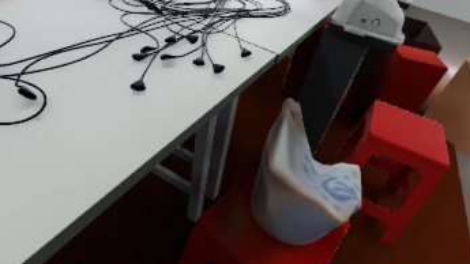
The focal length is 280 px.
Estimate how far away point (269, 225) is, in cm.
59.4
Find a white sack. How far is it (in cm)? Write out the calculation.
Location: (290, 176)
Edges: (264, 148), (337, 227)
Span in pixels = √((337 - 264)² + (227 - 148)²) = 108 px
Physical span ≈ 19.5 cm
Depth = focal length · physical span / span in pixels = 280 · 19.5 / 108 = 50.6 cm
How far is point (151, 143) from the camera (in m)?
0.379
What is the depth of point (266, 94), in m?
1.900
